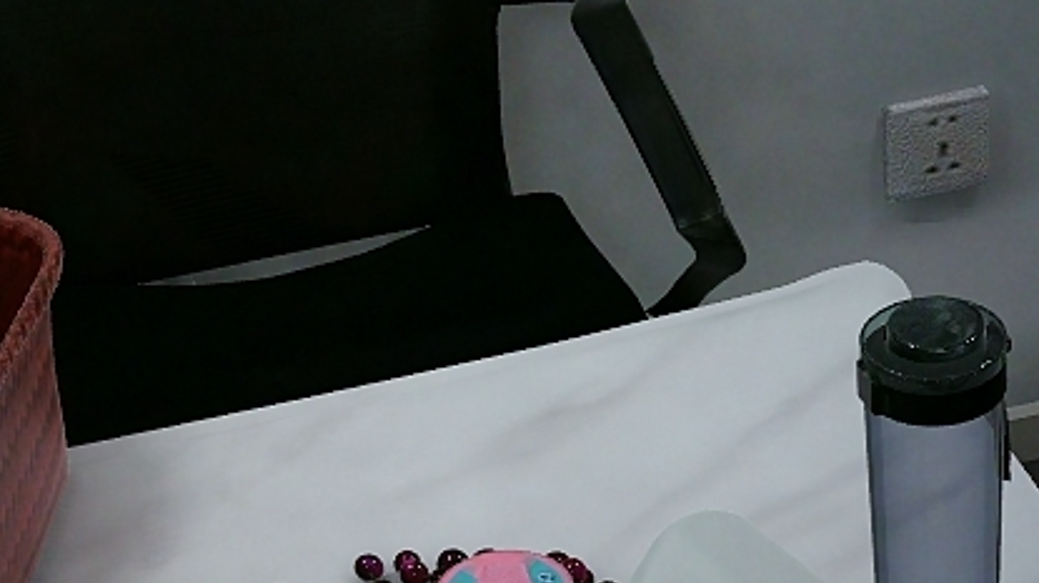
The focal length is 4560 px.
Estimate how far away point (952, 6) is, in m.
3.651
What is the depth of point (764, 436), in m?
2.751
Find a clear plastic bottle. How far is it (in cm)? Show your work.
Pixel: (955, 386)
Edge pixels: (869, 480), (1003, 480)
Span in pixels = 1003 - 869 = 134 px
True span: about 7.3 cm
Distance from the camera = focal length * true span / span in pixels = 4560 * 7.3 / 134 = 248.4 cm
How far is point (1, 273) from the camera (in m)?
2.741
